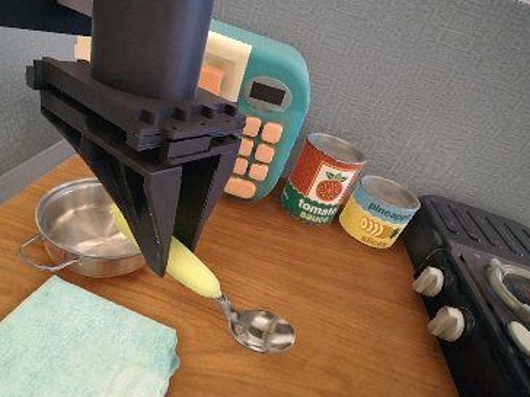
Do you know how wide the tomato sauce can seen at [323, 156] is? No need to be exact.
It measures about 6 cm.
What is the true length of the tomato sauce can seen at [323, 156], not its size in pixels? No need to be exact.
Roughly 10 cm.
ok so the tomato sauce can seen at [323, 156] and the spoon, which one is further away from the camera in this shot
The tomato sauce can lies farther out.
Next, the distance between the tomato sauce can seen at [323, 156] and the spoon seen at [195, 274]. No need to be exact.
It comes to 21 cm.
